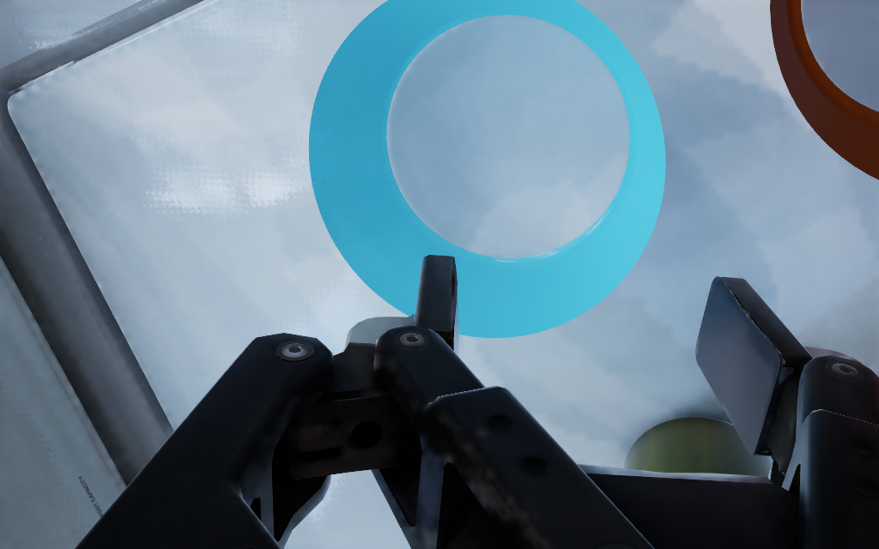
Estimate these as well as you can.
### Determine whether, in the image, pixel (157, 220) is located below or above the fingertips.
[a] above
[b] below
a

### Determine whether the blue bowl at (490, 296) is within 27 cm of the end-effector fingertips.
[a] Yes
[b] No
a

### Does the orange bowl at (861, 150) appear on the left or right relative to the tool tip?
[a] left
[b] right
b

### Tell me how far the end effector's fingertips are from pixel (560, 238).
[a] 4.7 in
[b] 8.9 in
a

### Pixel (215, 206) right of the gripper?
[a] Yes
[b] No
b

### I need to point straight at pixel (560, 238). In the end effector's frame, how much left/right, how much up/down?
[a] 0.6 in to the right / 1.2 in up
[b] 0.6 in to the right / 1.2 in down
b

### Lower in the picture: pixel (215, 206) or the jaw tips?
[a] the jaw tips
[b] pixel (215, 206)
a

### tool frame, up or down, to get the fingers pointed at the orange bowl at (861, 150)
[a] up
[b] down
a

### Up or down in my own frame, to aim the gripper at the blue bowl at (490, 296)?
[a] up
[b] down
b

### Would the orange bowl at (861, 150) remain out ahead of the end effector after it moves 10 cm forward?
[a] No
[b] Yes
a

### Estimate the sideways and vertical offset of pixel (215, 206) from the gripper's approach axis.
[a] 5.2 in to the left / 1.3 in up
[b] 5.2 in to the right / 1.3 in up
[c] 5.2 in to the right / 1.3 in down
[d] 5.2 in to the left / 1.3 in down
d

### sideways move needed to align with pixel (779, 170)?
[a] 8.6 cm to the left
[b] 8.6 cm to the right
b

